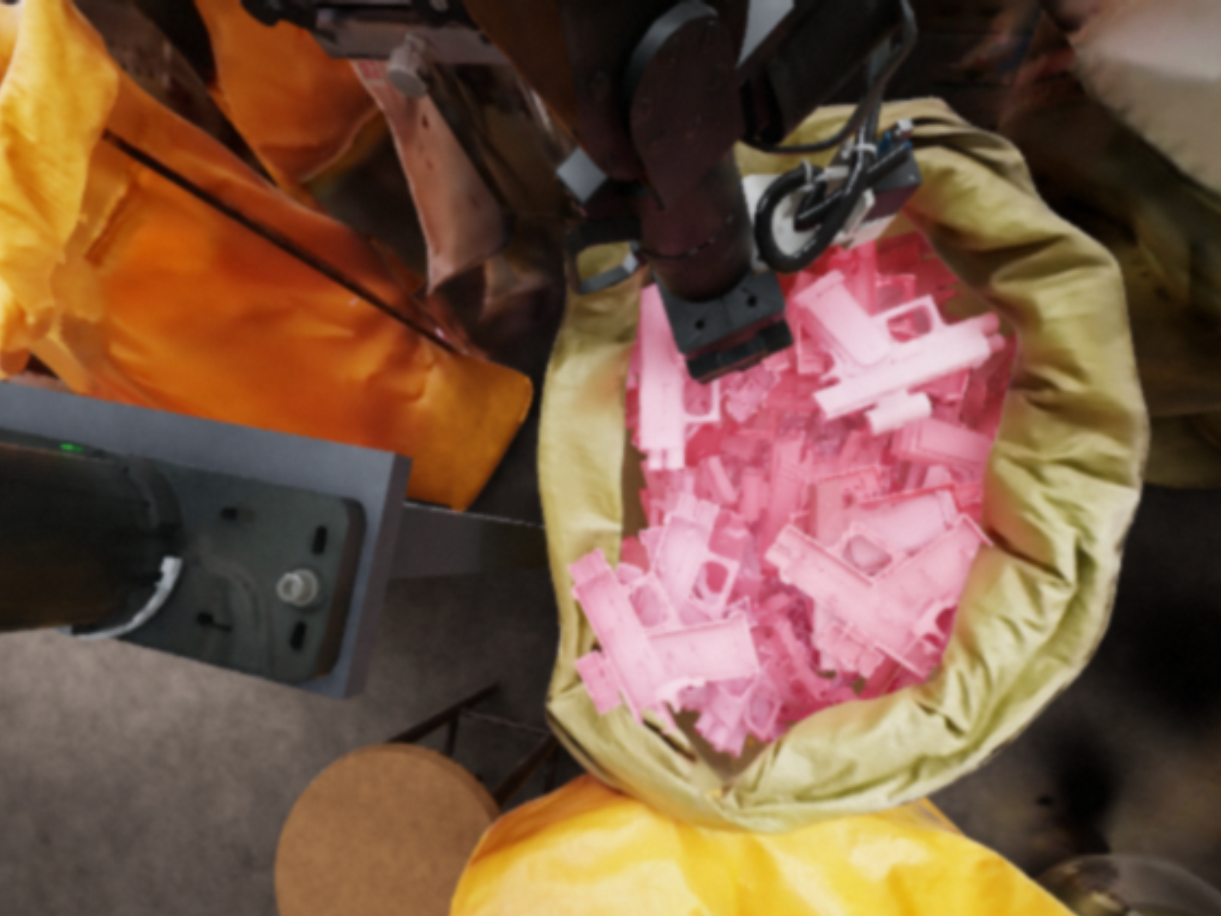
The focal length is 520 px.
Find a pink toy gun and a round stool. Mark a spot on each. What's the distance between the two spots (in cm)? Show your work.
Pink toy gun: at (666, 426), depth ≈ 40.9 cm
Round stool: at (410, 856), depth ≈ 60.8 cm
Difference across the image ≈ 55.0 cm
Depth difference = 60.8 - 40.9 = 19.9 cm
Straight-line distance = √(difference across the image² + depth difference²) = √(55.0² + 19.9²) = 58.5 cm
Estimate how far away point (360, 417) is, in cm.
85.9
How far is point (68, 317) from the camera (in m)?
0.494
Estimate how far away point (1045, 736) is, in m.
0.922
